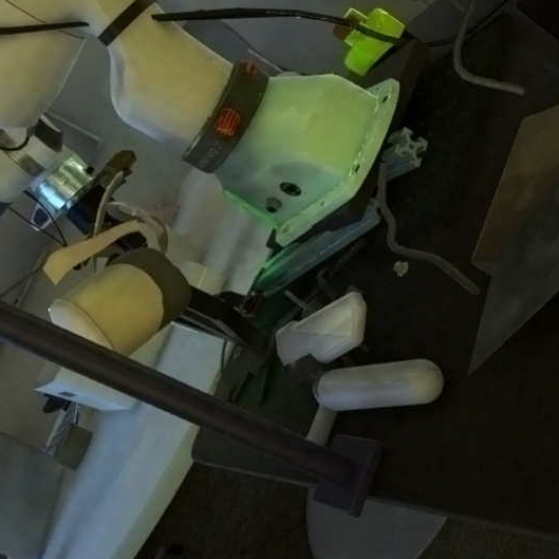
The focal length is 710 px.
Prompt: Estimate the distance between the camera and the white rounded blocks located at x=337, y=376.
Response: About 56.3 centimeters.

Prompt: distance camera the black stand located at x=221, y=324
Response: About 75.3 centimeters.

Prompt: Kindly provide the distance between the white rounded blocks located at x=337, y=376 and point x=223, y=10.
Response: About 39.1 centimeters.

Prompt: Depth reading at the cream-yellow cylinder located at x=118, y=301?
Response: About 67.9 centimeters.

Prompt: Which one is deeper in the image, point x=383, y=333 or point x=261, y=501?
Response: Point x=261, y=501.

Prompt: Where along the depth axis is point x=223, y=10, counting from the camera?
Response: About 71.5 centimeters.

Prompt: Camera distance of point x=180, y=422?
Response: About 107.0 centimeters.

